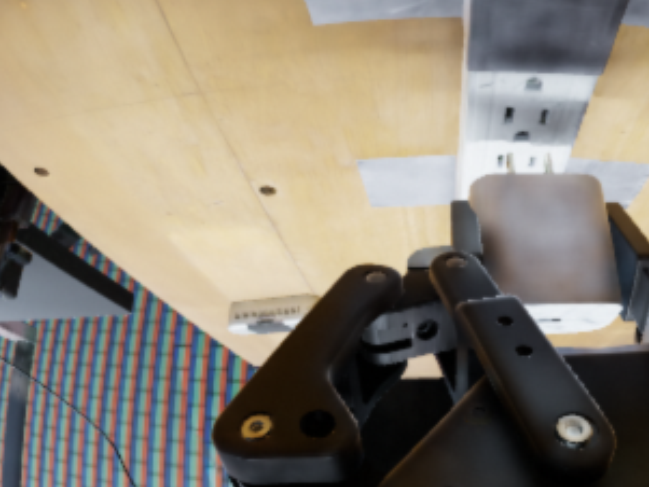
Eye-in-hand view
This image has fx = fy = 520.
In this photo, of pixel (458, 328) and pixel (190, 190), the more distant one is pixel (190, 190).
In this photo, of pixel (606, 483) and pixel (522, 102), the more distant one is pixel (522, 102).
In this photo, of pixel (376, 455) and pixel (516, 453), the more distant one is pixel (376, 455).
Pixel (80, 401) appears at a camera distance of 38.1 inches.
